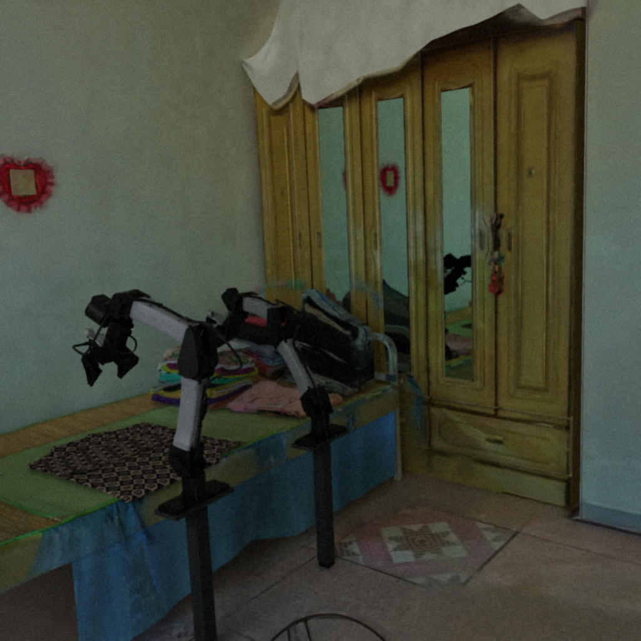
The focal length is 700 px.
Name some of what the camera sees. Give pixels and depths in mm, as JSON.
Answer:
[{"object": "yellow wardrobe drawer", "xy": [553, 455], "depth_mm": 2707}, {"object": "wardrobe door", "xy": [466, 363], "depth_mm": 2861}]

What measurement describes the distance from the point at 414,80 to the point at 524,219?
2.367ft

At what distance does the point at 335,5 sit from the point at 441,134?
0.745 meters

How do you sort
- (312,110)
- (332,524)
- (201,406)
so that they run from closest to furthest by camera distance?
(201,406) < (332,524) < (312,110)

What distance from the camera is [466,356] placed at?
285.4 cm

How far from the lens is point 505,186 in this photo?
264.9 cm

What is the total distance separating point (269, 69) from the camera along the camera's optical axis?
318.1cm

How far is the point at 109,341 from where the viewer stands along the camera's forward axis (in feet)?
6.056

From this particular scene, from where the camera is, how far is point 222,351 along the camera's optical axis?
2.750 m

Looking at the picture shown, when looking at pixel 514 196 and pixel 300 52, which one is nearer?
pixel 514 196

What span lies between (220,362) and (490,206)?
1.197m

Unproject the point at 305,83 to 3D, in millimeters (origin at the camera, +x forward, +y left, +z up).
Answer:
(3066, 64, 1032)

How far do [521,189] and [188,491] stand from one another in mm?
1636

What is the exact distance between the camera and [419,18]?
270.5 centimetres

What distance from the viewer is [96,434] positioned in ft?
7.965

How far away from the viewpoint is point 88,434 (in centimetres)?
243.3

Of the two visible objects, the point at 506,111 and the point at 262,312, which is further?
the point at 506,111

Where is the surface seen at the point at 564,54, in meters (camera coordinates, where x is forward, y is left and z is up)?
(2.442, -0.848, 0.922)
